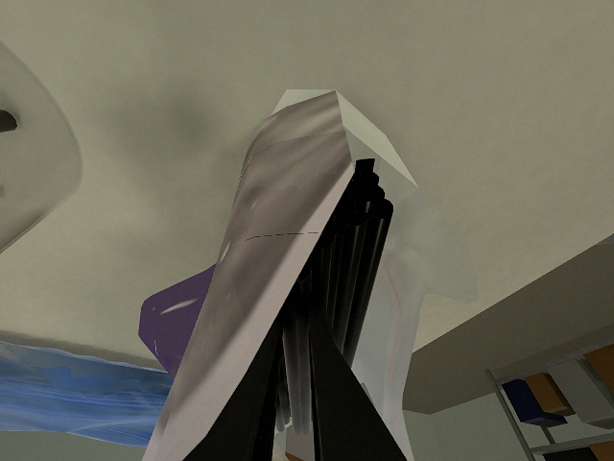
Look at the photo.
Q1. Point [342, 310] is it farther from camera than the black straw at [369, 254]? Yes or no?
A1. Yes.

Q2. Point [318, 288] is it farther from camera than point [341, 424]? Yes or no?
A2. Yes.

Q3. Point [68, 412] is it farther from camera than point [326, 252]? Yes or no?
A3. Yes.

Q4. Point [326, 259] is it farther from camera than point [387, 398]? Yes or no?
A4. No.

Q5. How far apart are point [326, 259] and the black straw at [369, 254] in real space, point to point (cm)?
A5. 1.9 centimeters.

